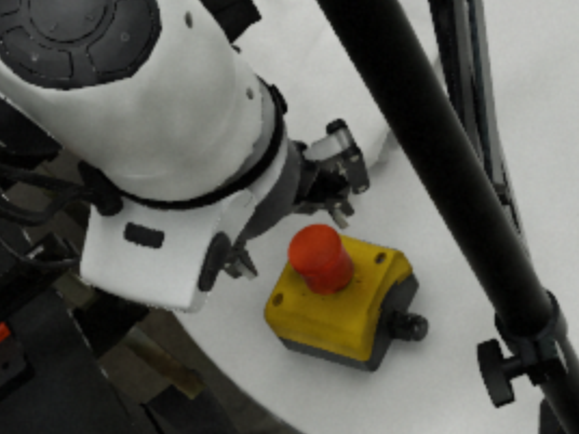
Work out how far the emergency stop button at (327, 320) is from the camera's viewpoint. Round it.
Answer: Around 95 cm.
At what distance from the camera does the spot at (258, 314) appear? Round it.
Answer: Around 104 cm.
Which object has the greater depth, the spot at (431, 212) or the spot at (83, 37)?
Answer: The spot at (431, 212).
